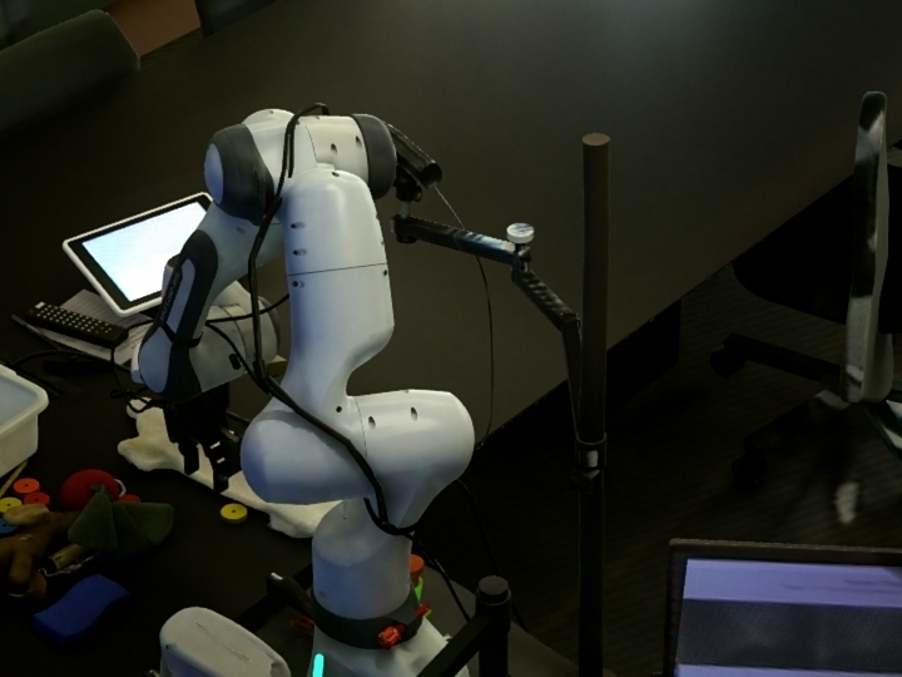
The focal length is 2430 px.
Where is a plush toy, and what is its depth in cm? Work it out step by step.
Location: (108, 528)
Edge pixels: (60, 495), (158, 546)
Apparent size = sqrt((158 - 60)^2 + (546 - 495)^2) = 110 px
Actual size ≈ 15.2 cm
Distance = focal length * actual size / apparent size = 2430 * 15.2 / 110 = 335.8 cm
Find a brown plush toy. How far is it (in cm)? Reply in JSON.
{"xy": [23, 549], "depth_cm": 320.2}
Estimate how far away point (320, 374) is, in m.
2.603
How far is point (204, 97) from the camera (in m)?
4.427
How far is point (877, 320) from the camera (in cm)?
428.2
